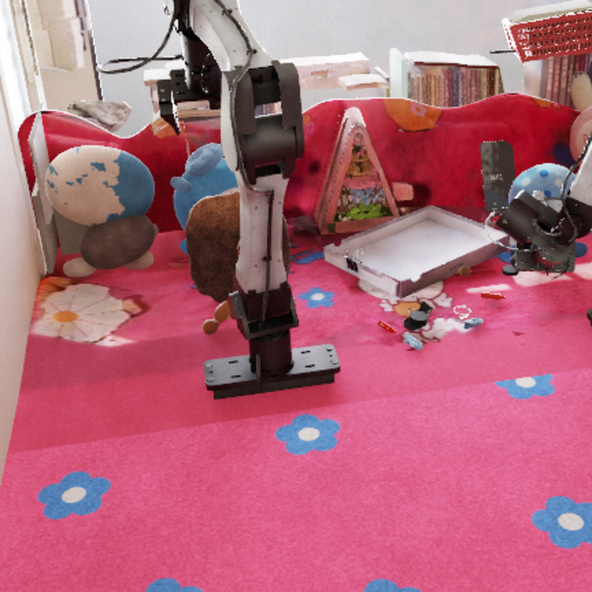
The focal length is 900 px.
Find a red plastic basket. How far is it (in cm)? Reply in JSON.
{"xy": [572, 26], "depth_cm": 185.0}
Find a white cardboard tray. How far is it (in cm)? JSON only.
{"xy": [435, 233], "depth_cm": 180.4}
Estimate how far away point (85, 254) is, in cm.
164.4
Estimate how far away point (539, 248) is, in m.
1.42
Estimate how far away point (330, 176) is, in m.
1.82
